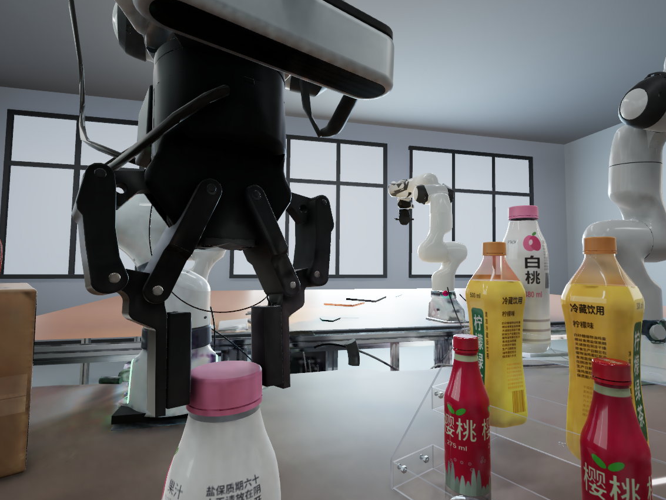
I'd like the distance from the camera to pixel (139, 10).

Approximately 0.138 meters

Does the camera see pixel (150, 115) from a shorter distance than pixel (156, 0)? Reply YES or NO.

NO

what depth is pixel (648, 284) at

Approximately 0.890 meters

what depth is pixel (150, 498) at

Approximately 0.457 meters

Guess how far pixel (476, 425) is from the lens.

Approximately 0.401 meters

